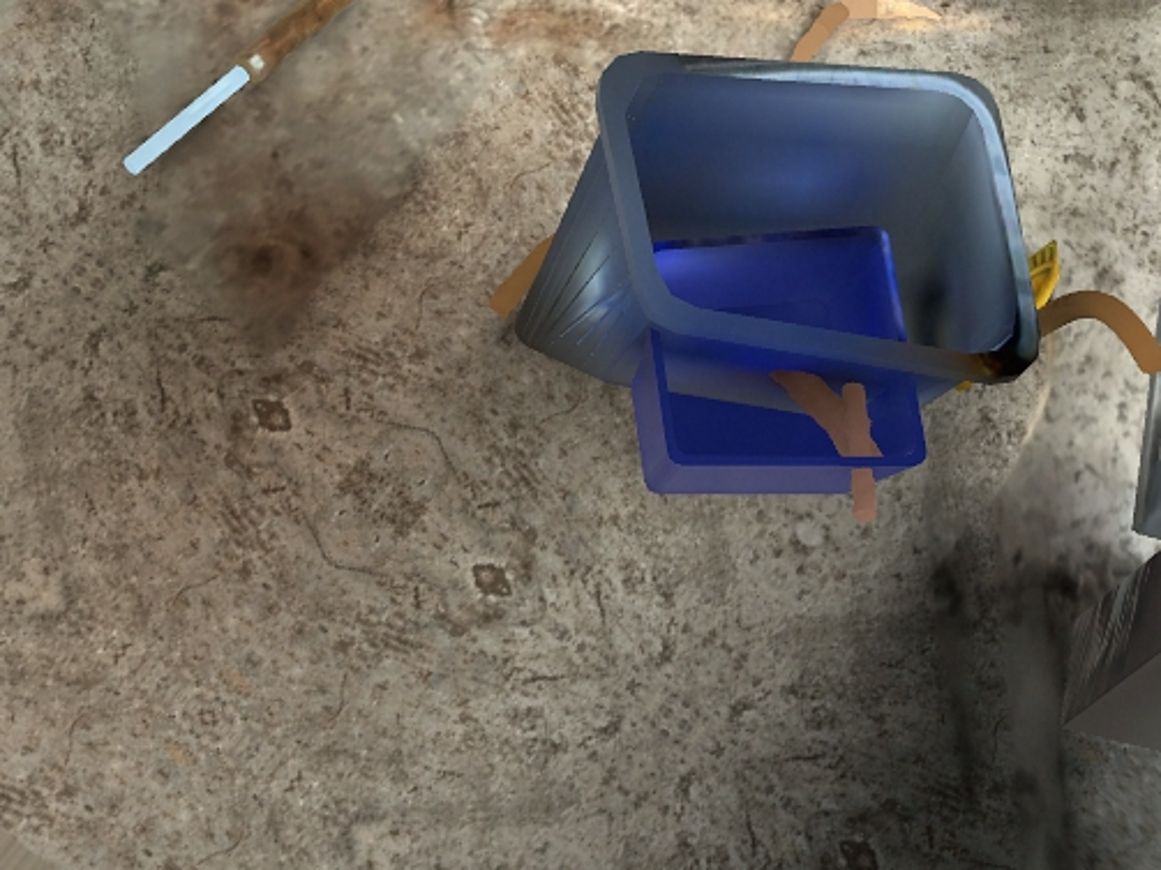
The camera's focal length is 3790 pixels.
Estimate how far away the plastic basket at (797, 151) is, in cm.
381.4
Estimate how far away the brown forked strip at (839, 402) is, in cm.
385.5
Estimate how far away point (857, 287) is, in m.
3.922
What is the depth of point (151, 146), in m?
3.861
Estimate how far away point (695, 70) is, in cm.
379.0
